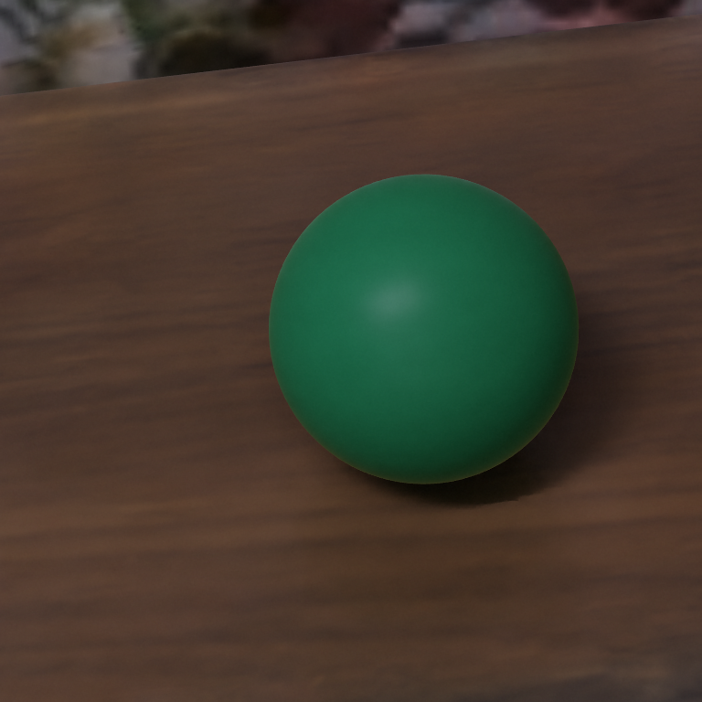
| depth at the green ball seen at (397, 336) | 38.9 centimeters |
| distance camera to the surface at (50, 115) | 55.4 centimeters |
| the surface at (68, 671) depth estimate | 40.0 centimeters |
| foreground pick, the surface at (142, 282) vs the surface at (521, 222) | The surface at (521, 222) |
